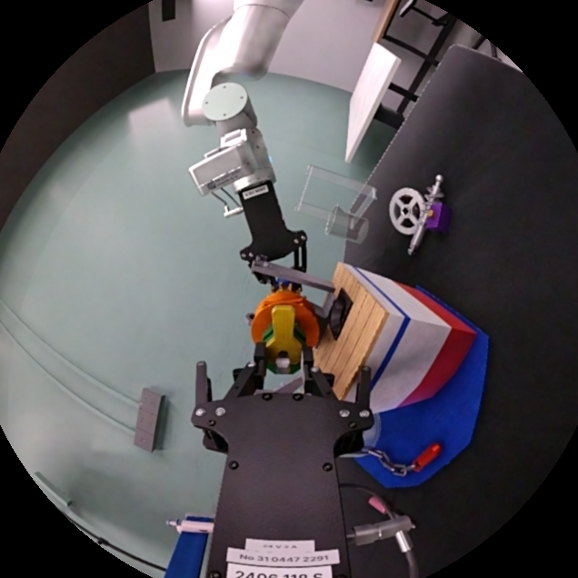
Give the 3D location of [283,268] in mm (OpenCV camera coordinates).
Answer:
(-7, -23, 250)

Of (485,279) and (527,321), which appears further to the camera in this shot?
(485,279)

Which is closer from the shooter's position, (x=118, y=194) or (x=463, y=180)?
(x=463, y=180)

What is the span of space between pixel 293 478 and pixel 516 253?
227 mm

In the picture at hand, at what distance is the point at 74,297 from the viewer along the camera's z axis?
709 millimetres

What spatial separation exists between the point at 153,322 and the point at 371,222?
852 millimetres

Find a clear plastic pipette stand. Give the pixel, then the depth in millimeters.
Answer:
(332,176), 485 millimeters

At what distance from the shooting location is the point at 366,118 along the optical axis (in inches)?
32.24

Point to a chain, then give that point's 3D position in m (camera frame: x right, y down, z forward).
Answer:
[431, 455], at (0.128, 0.150, 0.127)

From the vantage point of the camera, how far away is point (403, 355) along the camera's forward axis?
13.5 centimetres

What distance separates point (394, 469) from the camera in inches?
6.34

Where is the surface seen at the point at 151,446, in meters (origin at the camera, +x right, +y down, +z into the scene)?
(-0.522, 0.598, 0.566)

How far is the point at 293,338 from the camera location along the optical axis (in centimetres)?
15.1

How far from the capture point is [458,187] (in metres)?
0.202

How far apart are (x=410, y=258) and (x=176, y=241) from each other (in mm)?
927

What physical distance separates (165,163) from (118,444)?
1496 millimetres

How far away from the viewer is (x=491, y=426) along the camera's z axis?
0.096 metres

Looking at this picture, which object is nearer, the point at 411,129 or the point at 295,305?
the point at 295,305

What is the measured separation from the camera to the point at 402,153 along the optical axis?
14.80 inches
